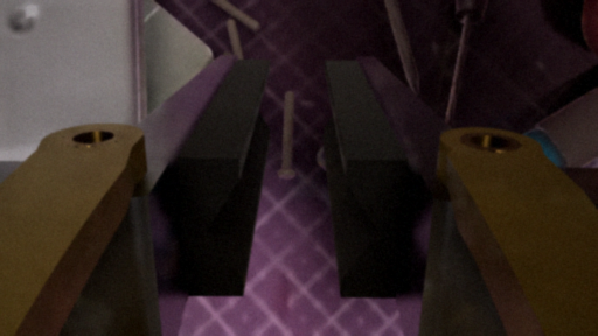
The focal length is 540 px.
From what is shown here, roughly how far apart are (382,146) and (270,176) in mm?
72

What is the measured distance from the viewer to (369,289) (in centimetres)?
7.3

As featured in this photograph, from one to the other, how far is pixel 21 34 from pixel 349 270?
0.10 metres

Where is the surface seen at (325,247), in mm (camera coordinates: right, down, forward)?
(7, 20, 135)

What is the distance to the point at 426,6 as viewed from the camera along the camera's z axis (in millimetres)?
154

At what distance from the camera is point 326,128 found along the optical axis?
0.13 m

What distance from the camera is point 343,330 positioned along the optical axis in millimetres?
129

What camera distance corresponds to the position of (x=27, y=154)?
12.2cm

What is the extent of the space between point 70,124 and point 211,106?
0.05 m

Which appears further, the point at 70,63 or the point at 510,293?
the point at 70,63

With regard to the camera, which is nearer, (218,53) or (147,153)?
(147,153)

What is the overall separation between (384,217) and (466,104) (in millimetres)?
87

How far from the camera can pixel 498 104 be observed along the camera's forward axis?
0.478ft

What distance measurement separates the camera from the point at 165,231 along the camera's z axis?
0.06 metres

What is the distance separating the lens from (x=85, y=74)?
0.418 ft

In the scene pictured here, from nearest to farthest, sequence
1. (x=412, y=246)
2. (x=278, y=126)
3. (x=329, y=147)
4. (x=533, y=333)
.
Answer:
1. (x=533, y=333)
2. (x=412, y=246)
3. (x=329, y=147)
4. (x=278, y=126)

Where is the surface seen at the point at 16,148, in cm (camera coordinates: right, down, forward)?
(-6.4, -0.4, 12.3)
